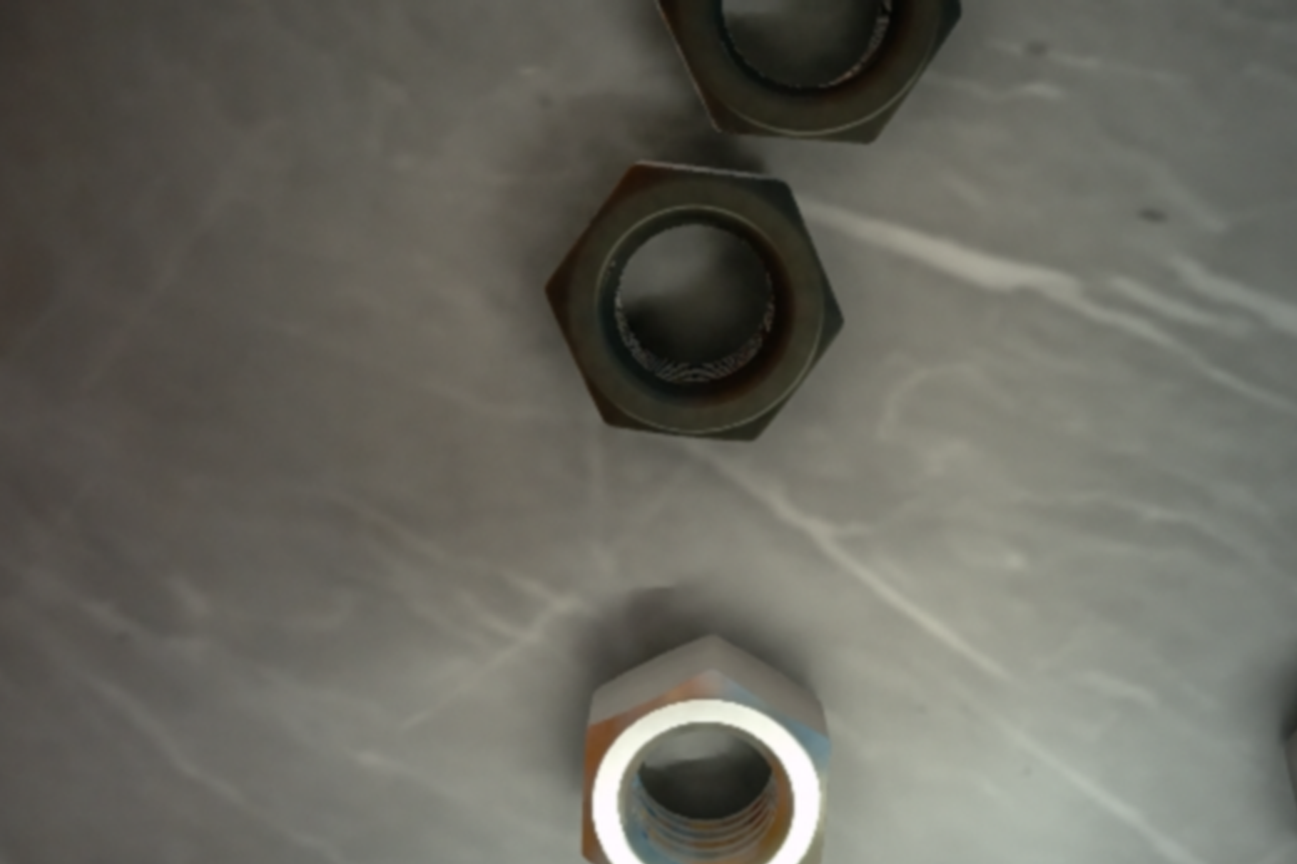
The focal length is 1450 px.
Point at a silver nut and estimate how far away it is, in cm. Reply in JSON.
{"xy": [695, 688], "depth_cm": 13.7}
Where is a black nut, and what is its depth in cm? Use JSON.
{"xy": [713, 399], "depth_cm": 12.9}
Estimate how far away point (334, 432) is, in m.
0.143
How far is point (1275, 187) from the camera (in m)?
0.138
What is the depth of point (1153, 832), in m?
0.153
